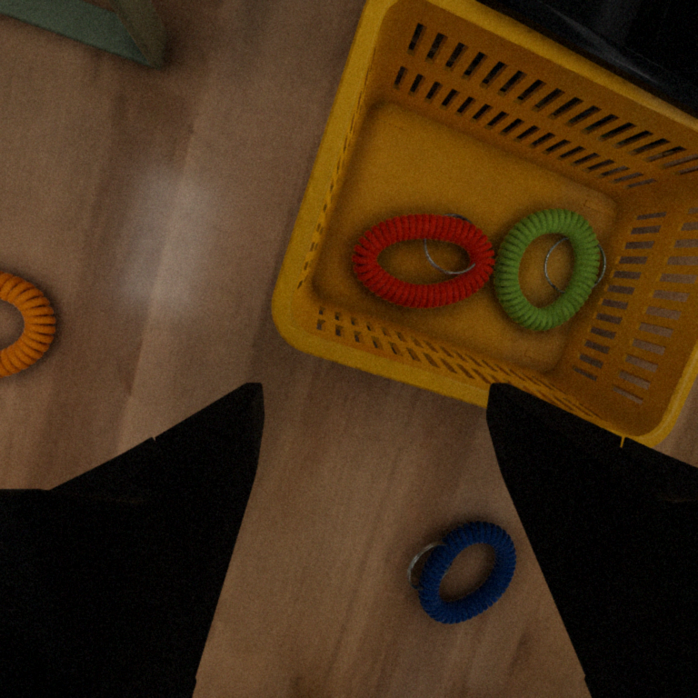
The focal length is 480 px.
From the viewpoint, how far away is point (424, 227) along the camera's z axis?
0.20 m

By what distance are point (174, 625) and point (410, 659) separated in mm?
230

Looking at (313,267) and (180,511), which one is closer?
(180,511)

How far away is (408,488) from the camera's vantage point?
23.4cm

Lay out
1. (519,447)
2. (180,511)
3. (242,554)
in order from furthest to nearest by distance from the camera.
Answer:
(242,554)
(519,447)
(180,511)

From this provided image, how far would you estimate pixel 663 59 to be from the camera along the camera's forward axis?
8.17 inches

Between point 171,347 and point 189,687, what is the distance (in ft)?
0.49

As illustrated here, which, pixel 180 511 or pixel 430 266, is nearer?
pixel 180 511

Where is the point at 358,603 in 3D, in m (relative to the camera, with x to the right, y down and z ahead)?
(0.005, 0.128, 0.242)

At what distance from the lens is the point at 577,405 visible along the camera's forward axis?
19.3cm

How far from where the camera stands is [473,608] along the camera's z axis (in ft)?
0.79

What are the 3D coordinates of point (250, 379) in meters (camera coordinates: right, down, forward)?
(-0.044, 0.013, 0.213)

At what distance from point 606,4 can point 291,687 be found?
0.35m

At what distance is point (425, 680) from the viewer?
10.10 inches

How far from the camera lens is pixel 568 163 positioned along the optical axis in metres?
0.20

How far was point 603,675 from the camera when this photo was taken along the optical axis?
0.07m

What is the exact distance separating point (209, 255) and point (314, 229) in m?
0.07
